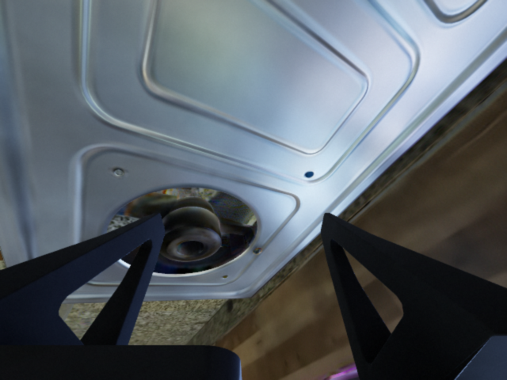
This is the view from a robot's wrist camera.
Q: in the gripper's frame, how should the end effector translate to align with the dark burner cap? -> The end effector points straight at the dark burner cap after shifting 63 millimeters to the left and 70 millimeters down.
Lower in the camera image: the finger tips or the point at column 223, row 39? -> In the camera image, the finger tips appear lower than the point at column 223, row 39.
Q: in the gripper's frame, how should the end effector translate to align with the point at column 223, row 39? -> The end effector points straight at the point at column 223, row 39 after shifting 10 millimeters to the left and 88 millimeters up.
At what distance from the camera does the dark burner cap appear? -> The dark burner cap appears at a camera distance of 210 millimeters.
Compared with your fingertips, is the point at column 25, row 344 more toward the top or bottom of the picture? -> The point at column 25, row 344 is nearer the bottom of the picture than the fingertips.
